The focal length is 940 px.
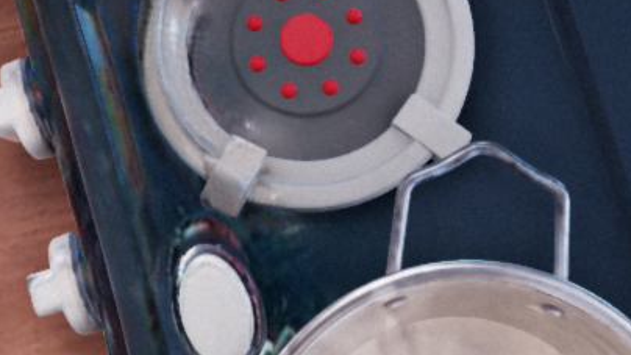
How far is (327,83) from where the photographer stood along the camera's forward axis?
8.84 inches

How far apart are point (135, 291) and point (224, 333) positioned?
0.024 m

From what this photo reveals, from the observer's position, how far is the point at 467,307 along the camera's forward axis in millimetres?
205

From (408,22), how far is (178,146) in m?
0.063

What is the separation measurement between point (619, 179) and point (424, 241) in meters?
0.050

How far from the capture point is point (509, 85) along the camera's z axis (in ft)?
0.764

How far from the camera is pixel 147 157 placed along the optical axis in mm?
229

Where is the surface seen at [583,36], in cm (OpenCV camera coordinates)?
(6.6, -3.5, 23.1)

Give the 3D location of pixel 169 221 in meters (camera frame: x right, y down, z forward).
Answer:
(-0.035, 0.011, 0.227)

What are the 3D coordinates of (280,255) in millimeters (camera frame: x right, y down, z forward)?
(-8, 19, 226)

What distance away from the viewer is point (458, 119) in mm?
231

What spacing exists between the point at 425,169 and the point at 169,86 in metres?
0.070

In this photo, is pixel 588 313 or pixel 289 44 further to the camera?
pixel 289 44

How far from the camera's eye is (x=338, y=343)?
200 mm

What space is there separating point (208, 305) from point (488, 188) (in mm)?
73

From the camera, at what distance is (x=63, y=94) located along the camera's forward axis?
0.231 meters

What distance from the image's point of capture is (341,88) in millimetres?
226

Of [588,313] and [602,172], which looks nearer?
[588,313]

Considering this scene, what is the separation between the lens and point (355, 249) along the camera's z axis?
0.226 metres

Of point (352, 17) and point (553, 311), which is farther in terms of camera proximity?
point (352, 17)

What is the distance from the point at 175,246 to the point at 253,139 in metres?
0.032
